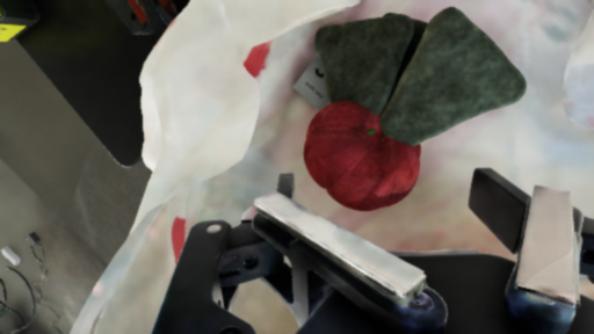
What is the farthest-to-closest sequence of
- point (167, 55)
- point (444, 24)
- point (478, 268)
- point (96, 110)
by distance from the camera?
point (96, 110), point (444, 24), point (167, 55), point (478, 268)

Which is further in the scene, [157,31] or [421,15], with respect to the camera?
[157,31]

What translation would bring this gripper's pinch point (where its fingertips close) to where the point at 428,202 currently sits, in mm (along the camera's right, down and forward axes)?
(56, 19, 68)

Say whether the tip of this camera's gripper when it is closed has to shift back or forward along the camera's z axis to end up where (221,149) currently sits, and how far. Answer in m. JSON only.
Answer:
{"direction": "back", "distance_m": 0.063}

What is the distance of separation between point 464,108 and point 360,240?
136 millimetres

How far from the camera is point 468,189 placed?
22.3 centimetres

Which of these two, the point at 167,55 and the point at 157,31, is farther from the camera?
the point at 157,31

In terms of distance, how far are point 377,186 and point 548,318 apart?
11.8 centimetres

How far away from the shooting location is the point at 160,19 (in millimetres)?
228

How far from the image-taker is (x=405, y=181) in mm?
186

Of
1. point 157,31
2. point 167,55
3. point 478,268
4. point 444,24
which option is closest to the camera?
point 478,268

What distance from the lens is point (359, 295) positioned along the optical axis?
74mm

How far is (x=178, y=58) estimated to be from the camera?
0.108m

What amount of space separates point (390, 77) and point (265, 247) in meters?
0.134

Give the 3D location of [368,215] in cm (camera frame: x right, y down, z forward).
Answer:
(5.8, 3.9, 25.7)

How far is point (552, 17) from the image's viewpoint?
18.0 centimetres

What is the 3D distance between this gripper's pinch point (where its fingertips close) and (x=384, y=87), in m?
0.061

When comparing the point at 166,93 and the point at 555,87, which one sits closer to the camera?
the point at 166,93

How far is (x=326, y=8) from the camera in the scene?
0.321ft

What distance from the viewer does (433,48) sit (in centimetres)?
17.5

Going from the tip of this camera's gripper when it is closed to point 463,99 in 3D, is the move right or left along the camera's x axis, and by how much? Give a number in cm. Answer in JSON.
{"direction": "right", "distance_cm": 5.2}

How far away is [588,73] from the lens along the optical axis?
0.148 m

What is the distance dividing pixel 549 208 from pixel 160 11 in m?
0.267

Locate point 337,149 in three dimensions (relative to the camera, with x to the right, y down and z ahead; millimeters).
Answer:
(23, -10, 182)

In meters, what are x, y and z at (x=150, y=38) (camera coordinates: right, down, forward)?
(-0.133, -0.116, 0.288)

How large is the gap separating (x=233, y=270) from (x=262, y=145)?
16.5 centimetres

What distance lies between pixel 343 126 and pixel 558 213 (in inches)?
4.43
